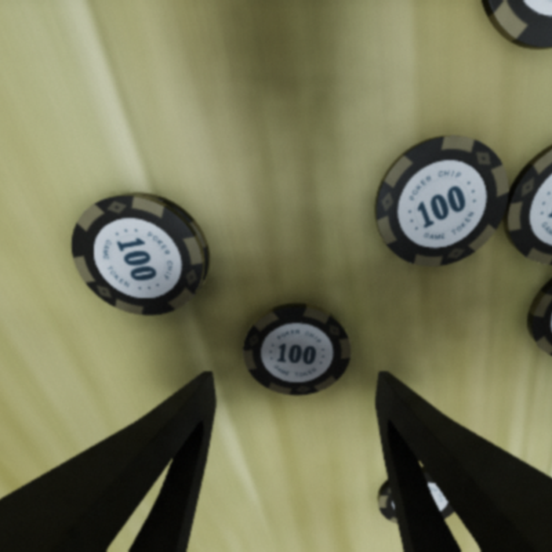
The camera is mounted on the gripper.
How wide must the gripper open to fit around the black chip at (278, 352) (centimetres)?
4.0cm.

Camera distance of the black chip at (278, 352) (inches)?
5.0in.

